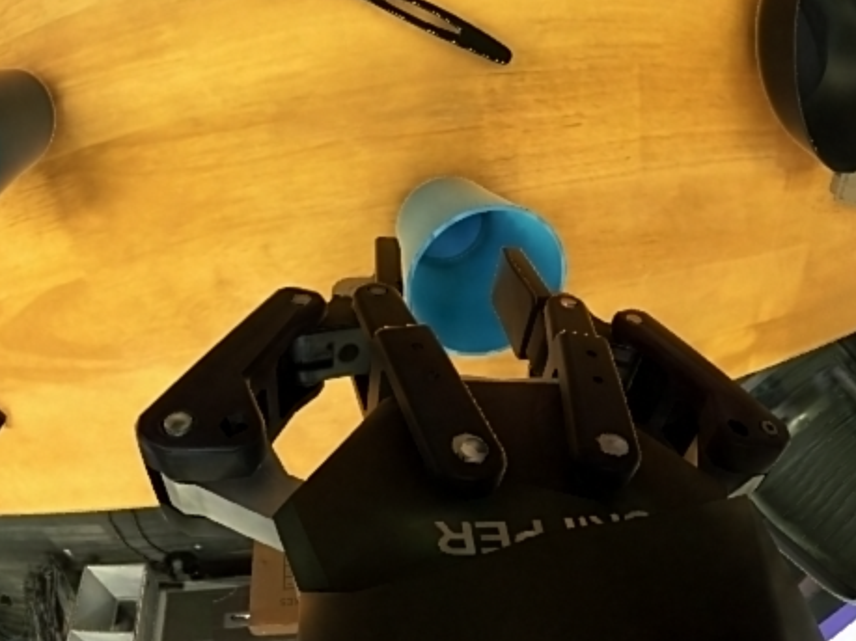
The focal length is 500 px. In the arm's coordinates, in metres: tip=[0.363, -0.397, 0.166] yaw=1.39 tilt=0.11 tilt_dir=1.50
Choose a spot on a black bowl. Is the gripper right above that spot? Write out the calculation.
Black bowl: pixel (808, 82)
Spot straight below the gripper: (389, 172)
Error right in the image ≈ 0.325 m
Error up in the image ≈ 0.122 m
Image right, in the arm's axes = (cos(yaw), sin(yaw)) = (cos(1.39), sin(1.39)) = (0.180, 0.984)
Image up, in the arm's axes = (-sin(yaw), cos(yaw)) = (-0.984, 0.180)
Move = error right * image right + error up * image up = 0.325 * (0.180, 0.984) + 0.122 * (-0.984, 0.180) = (-0.062, 0.342) m
Target = tip + move = (0.363, -0.397) + (-0.062, 0.342) = (0.301, -0.055) m
Distance to move = sqrt((-0.062)^2 + 0.342^2) = 0.348 m
Lined up (within 0.02 m)? 0.348 >= 0.02, so no
